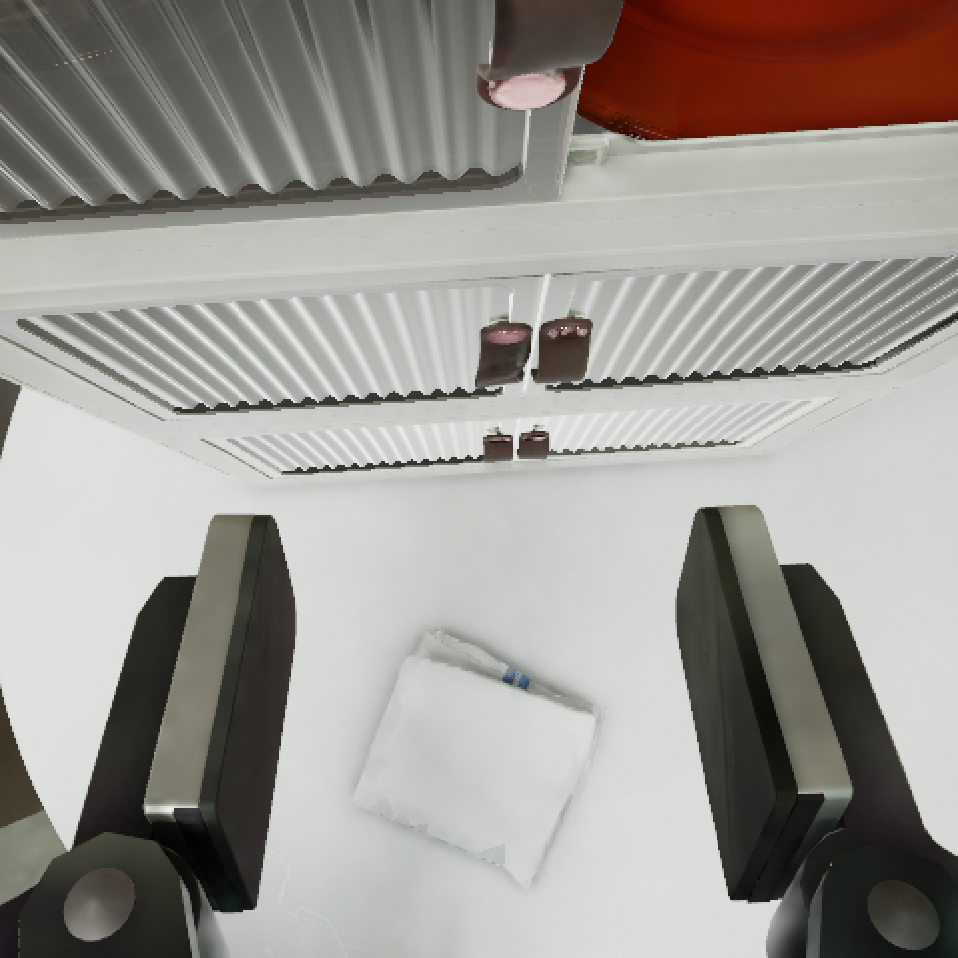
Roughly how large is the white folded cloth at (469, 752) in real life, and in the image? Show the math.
Real size ≈ 17.4 cm
Edge pixels: (385, 714), (578, 801)
Size in pixels = √((578 − 385)² + (801 − 714)²) = 212 px
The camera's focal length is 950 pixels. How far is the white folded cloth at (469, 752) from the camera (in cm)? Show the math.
Depth = focal length × real size / size in pixels = 950 × 17.4 / 212 = 78.0 cm
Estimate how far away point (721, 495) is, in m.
0.820
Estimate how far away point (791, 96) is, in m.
0.271
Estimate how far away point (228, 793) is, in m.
0.083
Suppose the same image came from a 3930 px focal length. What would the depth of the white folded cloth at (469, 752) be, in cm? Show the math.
Depth = focal length × real size / size in pixels = 3930 × 17.4 / 212 = 322.6 cm
